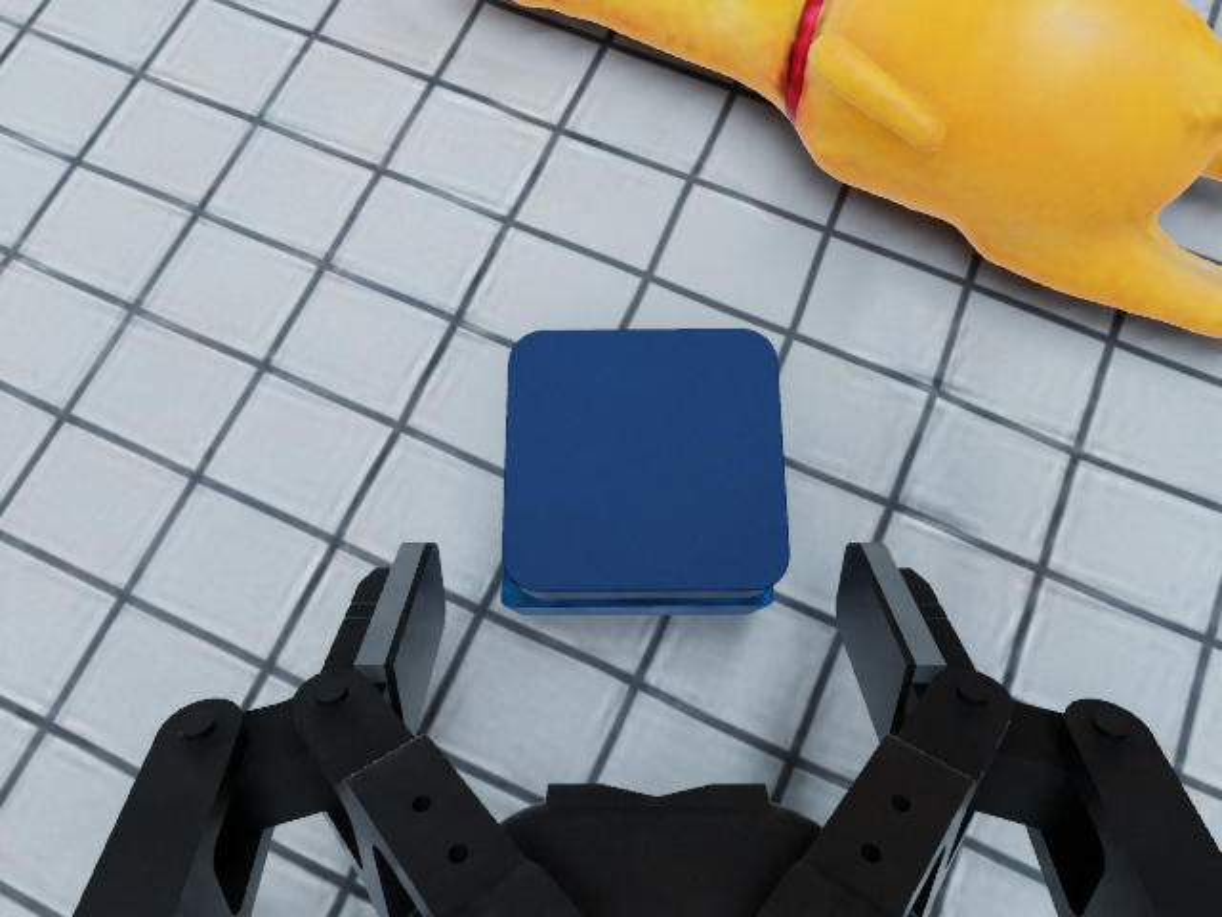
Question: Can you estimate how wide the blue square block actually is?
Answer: about 2.5 inches

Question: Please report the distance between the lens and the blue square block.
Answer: about 7.2 inches

